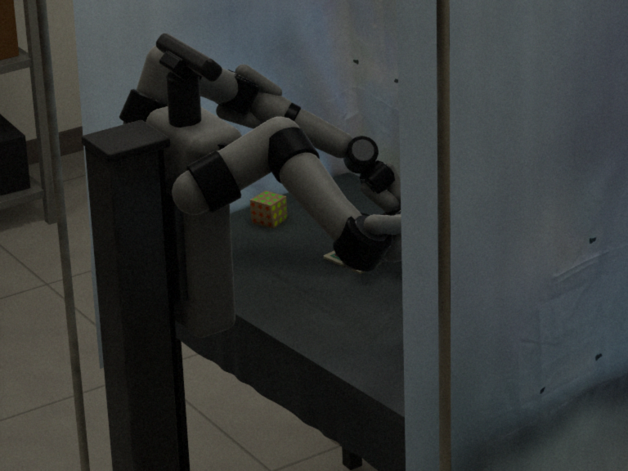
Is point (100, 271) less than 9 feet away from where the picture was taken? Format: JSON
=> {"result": false}
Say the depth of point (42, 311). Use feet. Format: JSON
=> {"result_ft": 18.9}
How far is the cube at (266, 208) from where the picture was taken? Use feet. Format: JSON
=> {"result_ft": 14.7}
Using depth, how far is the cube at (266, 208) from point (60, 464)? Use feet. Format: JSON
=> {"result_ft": 3.2}
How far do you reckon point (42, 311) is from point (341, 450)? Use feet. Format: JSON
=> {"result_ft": 3.7}
